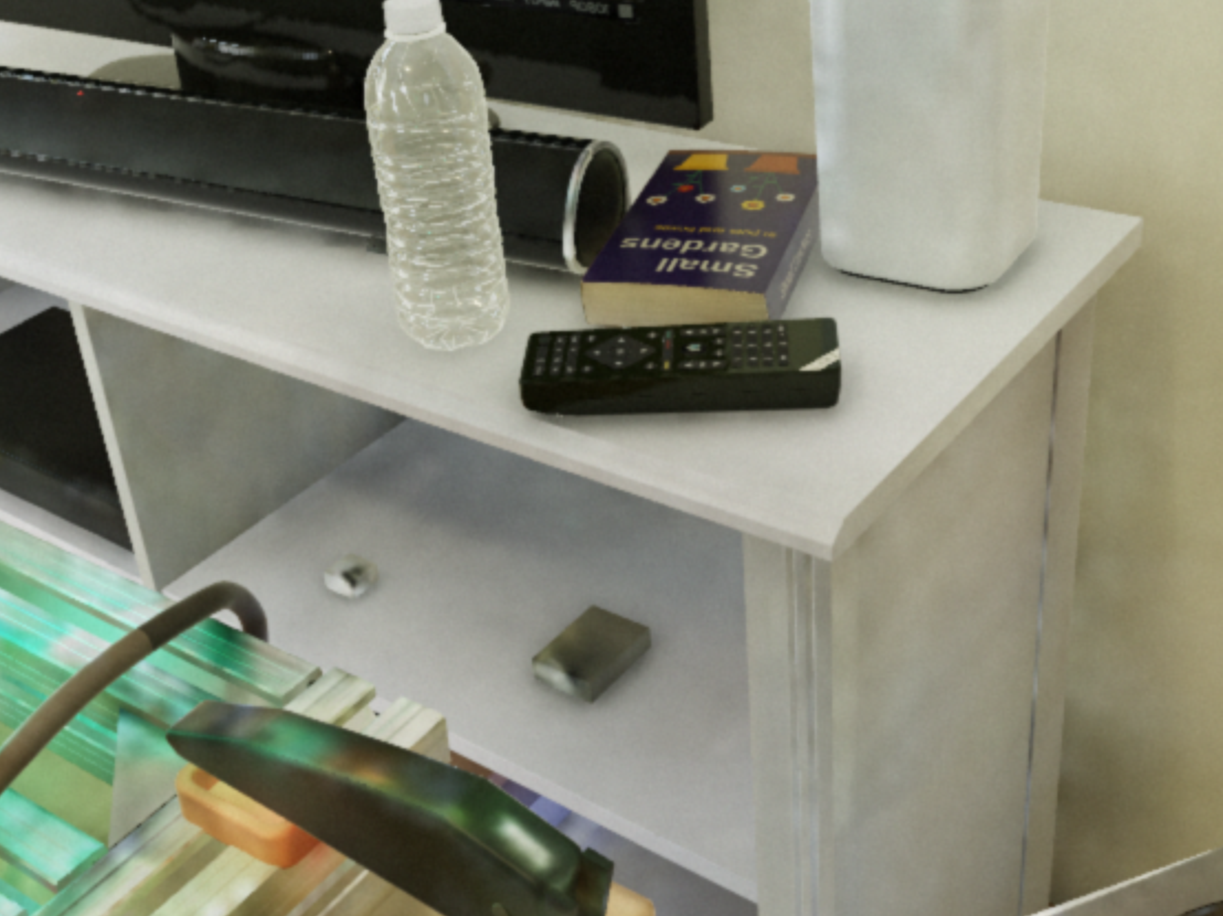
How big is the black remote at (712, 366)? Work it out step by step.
True span ~ 15.8 cm
Opposite edges: (521, 372), (840, 363)
Apparent span = sqrt((840 - 521)**2 + (372 - 363)**2) = 319 px
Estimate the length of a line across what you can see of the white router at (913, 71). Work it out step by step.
True span ~ 12.4 cm
Opposite edges: (812, 66), (1043, 79)
Apparent span = sqrt((1043 - 812)**2 + (79 - 66)**2) = 231 px
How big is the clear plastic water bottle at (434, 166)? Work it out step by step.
True span ~ 17.2 cm
Opposite edges: (414, 33), (462, 346)
Apparent span = sqrt((462 - 414)**2 + (346 - 33)**2) = 317 px
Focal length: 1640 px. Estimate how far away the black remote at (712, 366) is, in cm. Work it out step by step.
Distance from the camera = focal length * true span / apparent span = 1640 * 15.8 / 319 = 81.2 cm
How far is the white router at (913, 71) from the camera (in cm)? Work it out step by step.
Distance from the camera = focal length * true span / apparent span = 1640 * 12.4 / 231 = 88.0 cm
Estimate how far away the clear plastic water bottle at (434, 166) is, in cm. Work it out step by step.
Distance from the camera = focal length * true span / apparent span = 1640 * 17.2 / 317 = 89.0 cm
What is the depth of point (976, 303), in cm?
88.6
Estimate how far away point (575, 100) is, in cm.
109.4
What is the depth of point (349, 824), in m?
0.34
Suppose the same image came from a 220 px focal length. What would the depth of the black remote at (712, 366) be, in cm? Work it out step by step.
Distance from the camera = focal length * true span / apparent span = 220 * 15.8 / 319 = 10.9 cm
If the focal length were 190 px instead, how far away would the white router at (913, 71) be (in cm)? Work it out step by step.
Distance from the camera = focal length * true span / apparent span = 190 * 12.4 / 231 = 10.2 cm
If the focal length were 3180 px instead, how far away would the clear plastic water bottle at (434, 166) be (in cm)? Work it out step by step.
Distance from the camera = focal length * true span / apparent span = 3180 * 17.2 / 317 = 172.5 cm
